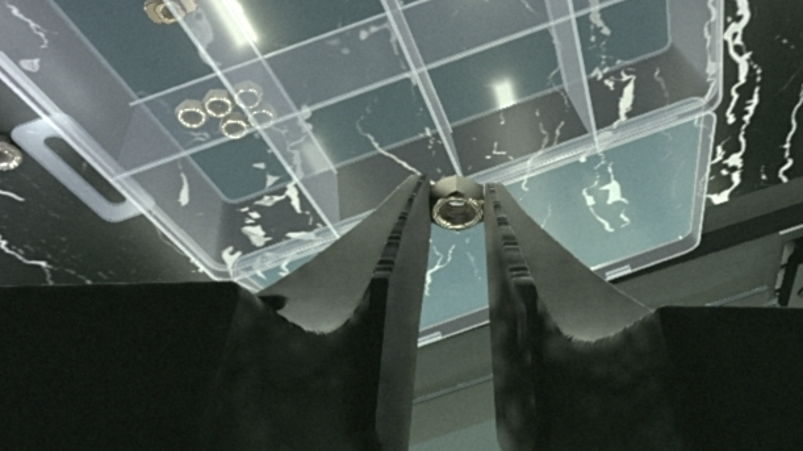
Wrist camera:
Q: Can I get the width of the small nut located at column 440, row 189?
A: 1.2 centimeters
